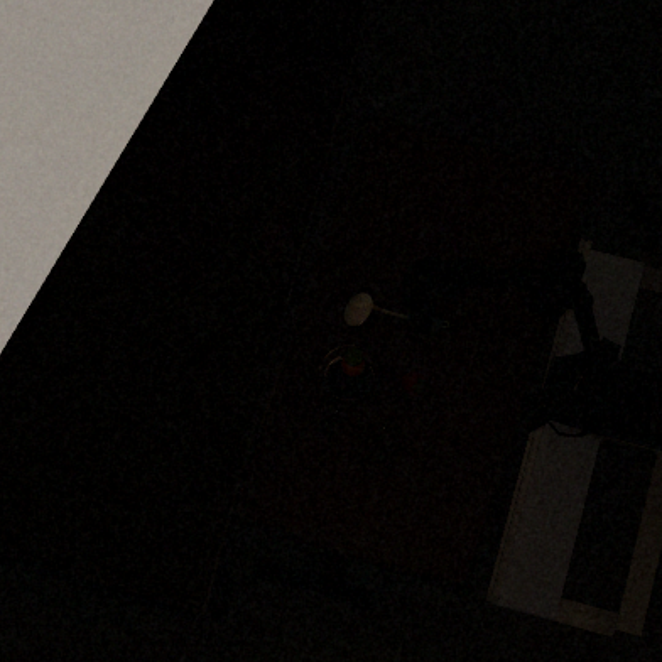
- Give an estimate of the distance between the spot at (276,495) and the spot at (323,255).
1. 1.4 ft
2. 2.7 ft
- 1
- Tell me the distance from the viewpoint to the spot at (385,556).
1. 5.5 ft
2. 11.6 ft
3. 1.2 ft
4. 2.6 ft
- 2
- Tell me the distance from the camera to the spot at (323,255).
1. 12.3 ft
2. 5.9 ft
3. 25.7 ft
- 1
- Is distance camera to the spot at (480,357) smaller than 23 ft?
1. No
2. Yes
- 2
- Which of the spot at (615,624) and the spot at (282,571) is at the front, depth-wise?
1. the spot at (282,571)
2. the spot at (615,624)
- 2
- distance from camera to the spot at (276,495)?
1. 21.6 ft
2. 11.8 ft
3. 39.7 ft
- 2
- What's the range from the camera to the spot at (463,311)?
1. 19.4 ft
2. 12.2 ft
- 2
